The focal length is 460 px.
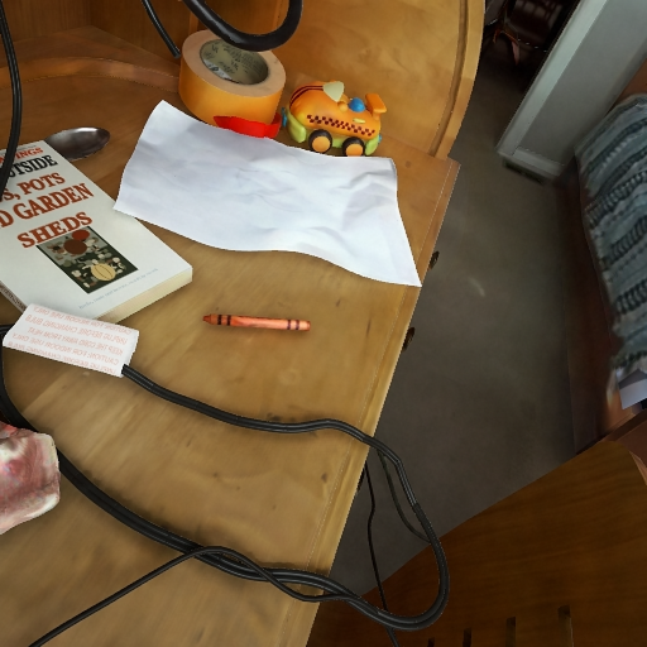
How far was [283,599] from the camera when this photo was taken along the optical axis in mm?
231

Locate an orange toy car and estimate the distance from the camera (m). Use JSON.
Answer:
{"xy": [325, 104], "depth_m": 0.535}

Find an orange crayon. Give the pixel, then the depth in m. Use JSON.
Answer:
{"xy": [276, 322], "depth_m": 0.346}

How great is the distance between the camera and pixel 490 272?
1.89 metres

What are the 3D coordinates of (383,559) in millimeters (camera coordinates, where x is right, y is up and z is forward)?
(128, -502, 989)

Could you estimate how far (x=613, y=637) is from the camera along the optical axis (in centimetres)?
26.1

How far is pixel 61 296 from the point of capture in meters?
0.30

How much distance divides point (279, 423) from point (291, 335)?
0.09 metres

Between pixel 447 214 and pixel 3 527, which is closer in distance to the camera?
pixel 3 527

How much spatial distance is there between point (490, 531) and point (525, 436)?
105.4 cm

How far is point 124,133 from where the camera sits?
475 millimetres

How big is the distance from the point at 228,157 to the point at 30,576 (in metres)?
0.41

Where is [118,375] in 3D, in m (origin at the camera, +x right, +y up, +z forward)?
(-0.121, -0.031, 0.275)

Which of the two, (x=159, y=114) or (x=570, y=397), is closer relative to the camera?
(x=159, y=114)

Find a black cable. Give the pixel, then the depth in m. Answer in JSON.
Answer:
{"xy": [54, 330], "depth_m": 0.273}

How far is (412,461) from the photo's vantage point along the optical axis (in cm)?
117.4

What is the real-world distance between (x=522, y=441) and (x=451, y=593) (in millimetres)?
1043

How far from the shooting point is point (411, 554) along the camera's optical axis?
39.90 inches

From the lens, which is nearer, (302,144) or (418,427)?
(302,144)

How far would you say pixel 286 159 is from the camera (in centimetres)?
52.1
